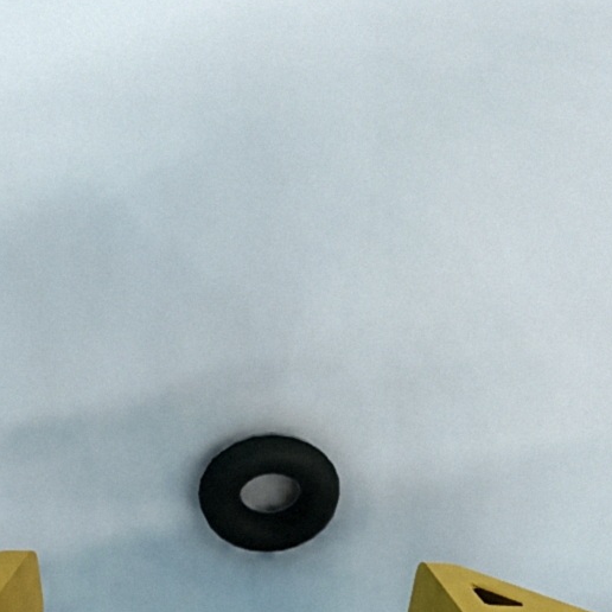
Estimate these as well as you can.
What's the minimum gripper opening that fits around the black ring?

Approximately 25 mm

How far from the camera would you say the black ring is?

Approximately 106 mm

